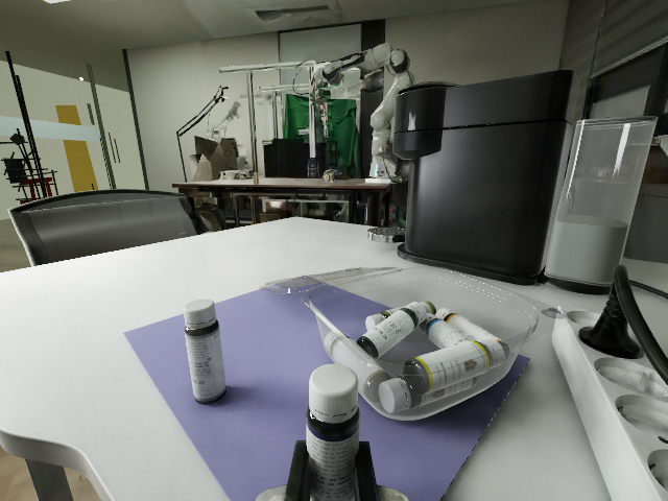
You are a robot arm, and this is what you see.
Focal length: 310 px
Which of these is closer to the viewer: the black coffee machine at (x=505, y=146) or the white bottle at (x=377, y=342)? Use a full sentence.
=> For the black coffee machine at (x=505, y=146) versus the white bottle at (x=377, y=342), closer to the camera is the white bottle.
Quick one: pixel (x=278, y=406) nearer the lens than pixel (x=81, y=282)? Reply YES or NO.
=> YES
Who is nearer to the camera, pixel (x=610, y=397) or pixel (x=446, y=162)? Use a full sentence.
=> From the camera's viewpoint, the closer of pixel (x=610, y=397) and pixel (x=446, y=162) is pixel (x=610, y=397).
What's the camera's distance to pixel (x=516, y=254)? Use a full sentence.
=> Pixel (x=516, y=254) has a depth from the camera of 473 millimetres.
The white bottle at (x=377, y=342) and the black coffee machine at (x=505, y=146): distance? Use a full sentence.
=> Going straight from the white bottle at (x=377, y=342) to the black coffee machine at (x=505, y=146) covers 365 millimetres.
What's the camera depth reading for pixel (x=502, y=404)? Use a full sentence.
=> Along the camera's viewing axis, pixel (x=502, y=404) is 238 millimetres out.
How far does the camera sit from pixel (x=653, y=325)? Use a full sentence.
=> The depth of pixel (x=653, y=325) is 354 millimetres.
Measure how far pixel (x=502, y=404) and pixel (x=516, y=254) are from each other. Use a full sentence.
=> Pixel (x=502, y=404) and pixel (x=516, y=254) are 300 millimetres apart.
